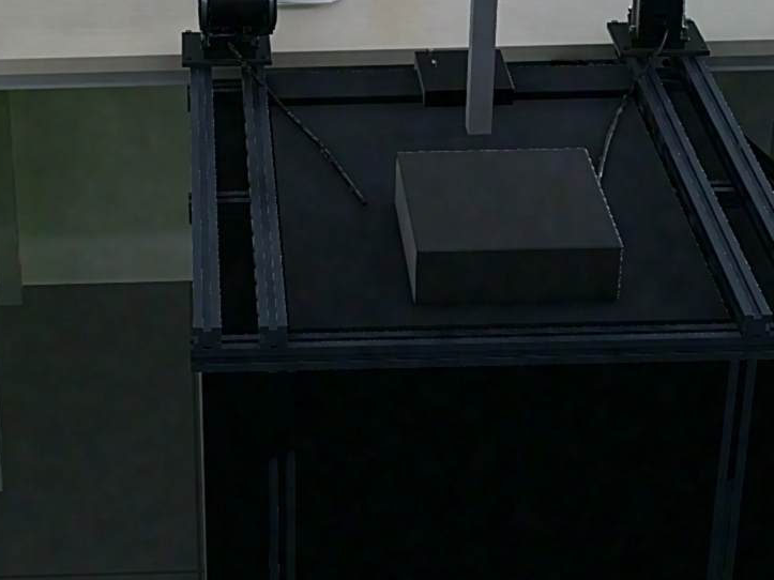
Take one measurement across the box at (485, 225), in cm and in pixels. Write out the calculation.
True size ≈ 24.4 cm
Opposite edges: (400, 228), (614, 223)
Size in pixels = sqrt((614 - 400)^2 + (228 - 223)^2) = 214 px
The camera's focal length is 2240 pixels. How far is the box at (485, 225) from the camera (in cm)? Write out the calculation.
Distance from the camera = focal length * true size / size in pixels = 2240 * 24.4 / 214 = 255.4 cm
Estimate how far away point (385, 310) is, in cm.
250.9
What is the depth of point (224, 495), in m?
2.547
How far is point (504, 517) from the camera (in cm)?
257.2
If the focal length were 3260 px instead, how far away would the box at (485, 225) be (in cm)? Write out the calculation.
Distance from the camera = focal length * true size / size in pixels = 3260 * 24.4 / 214 = 371.7 cm
